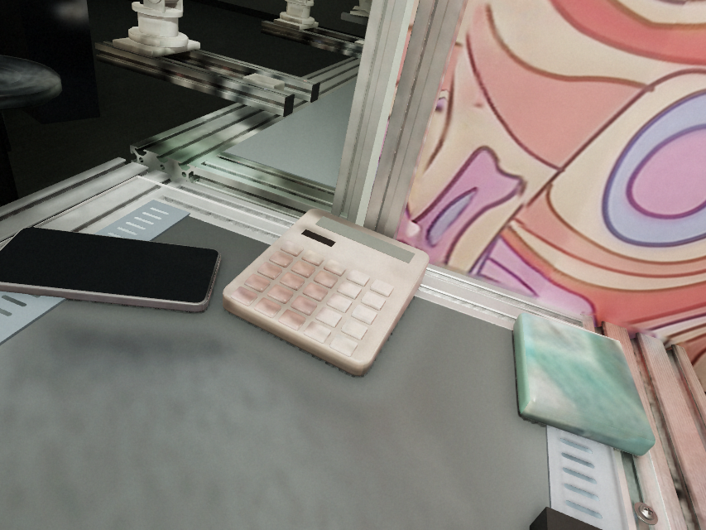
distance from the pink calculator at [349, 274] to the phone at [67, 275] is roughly 207 mm
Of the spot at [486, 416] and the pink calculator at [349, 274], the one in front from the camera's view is the spot at [486, 416].
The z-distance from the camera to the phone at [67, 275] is 318 mm.
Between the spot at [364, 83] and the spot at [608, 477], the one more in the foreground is the spot at [608, 477].
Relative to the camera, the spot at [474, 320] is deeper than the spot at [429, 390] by 74 mm.
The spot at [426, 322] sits 372 mm from the camera.
